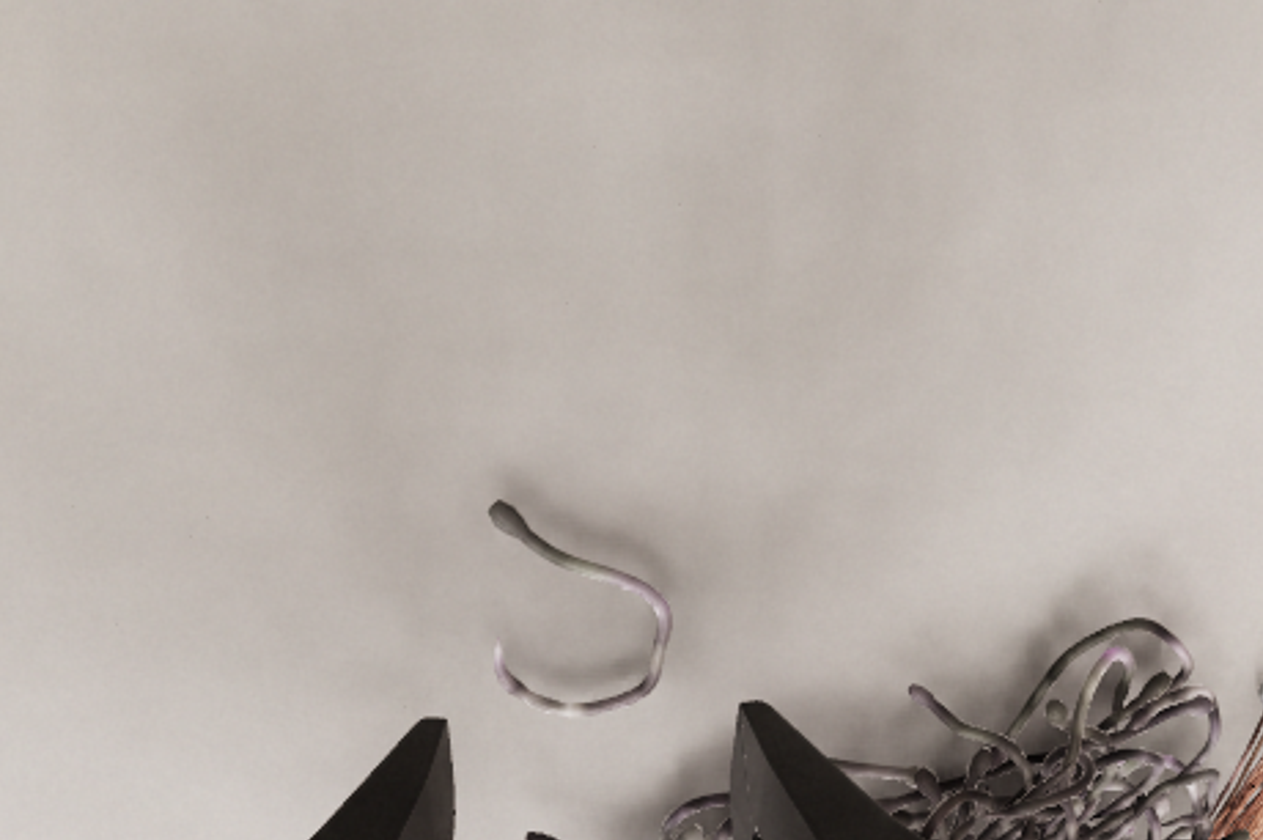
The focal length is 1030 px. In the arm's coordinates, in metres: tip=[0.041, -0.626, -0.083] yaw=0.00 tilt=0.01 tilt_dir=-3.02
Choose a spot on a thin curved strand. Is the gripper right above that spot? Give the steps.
Thin curved strand: pixel (517, 528)
Going straight down, the gripper lands at: (590, 686)
Gap right in the picture: about -0.008 m
Gap up in the picture: about 0.025 m
Picture right, in the arm's axes = (cos(yaw), sin(yaw)) = (cos(0.00), sin(0.00)) = (1.000, 0.000)
Picture up, in the arm's axes = (-sin(yaw), cos(yaw)) = (0.000, 1.000)
Move = gap right * picture right + gap up * picture up = -0.008 * (1.000, 0.000) + 0.025 * (0.000, 1.000) = (-0.008, 0.025) m
New position = tip + move = (0.041, -0.626) + (-0.008, 0.025) = (0.033, -0.601) m
Length of the move = sqrt((-0.008)^2 + 0.025^2) = 0.026 m
Lined up (within 0.02 m)? 0.026 >= 0.02, so no
